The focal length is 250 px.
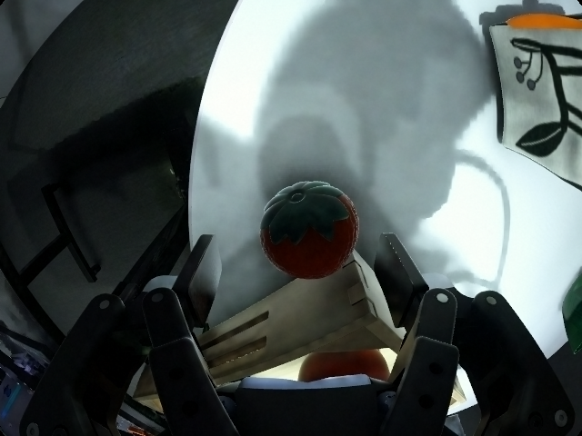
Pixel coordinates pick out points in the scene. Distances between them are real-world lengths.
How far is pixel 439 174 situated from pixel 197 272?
0.133 m

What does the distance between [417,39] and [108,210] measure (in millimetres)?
1271

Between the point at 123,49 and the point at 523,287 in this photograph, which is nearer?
the point at 523,287

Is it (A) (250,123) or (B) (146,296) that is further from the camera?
(A) (250,123)

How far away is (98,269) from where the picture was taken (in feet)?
3.538

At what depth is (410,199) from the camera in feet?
0.430

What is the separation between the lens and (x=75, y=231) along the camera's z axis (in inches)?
40.06

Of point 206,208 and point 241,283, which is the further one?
point 241,283

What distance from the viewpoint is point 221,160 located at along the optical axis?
121 millimetres

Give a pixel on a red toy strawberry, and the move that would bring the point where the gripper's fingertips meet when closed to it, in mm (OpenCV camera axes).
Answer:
(289, 232), offset (-4, -6, -24)

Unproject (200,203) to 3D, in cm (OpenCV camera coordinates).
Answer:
(-5.1, -0.8, 13.3)

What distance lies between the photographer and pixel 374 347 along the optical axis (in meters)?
0.111

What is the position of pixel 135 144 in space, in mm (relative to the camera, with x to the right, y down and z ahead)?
(-613, -289, 820)

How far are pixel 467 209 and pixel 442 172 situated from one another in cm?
3.7

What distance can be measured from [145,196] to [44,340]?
87.1 cm

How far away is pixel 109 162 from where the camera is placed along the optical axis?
0.847 meters

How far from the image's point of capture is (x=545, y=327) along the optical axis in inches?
9.34

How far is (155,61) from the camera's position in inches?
26.49
